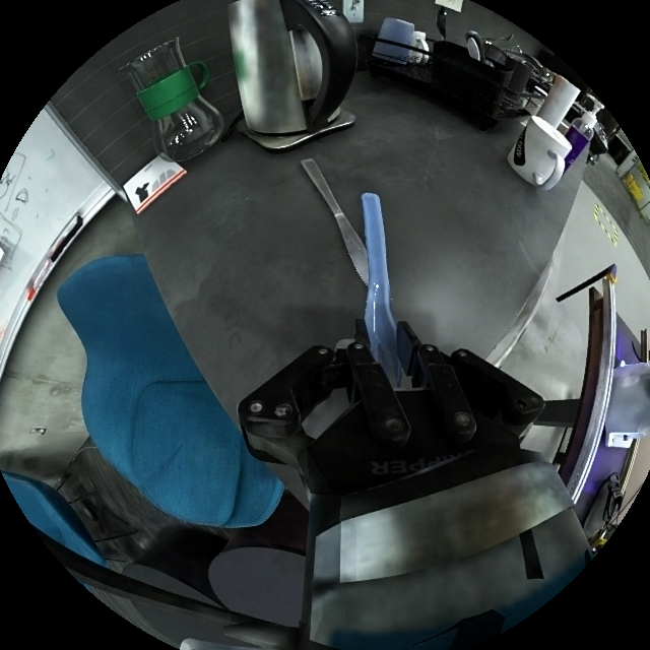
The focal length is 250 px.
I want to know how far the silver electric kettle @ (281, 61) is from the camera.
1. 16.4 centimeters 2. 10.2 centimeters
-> 1. 16.4 centimeters
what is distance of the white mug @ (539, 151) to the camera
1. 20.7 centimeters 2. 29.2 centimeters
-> 1. 20.7 centimeters
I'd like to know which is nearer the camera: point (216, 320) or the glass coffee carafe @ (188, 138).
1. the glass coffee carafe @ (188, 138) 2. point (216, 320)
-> 2. point (216, 320)
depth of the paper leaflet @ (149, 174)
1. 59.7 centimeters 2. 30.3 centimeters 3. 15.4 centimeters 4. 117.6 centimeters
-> 2. 30.3 centimeters
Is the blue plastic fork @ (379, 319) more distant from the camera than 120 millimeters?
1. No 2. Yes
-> 2. Yes
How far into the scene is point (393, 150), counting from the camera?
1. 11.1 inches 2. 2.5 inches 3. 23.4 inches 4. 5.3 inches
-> 1. 11.1 inches
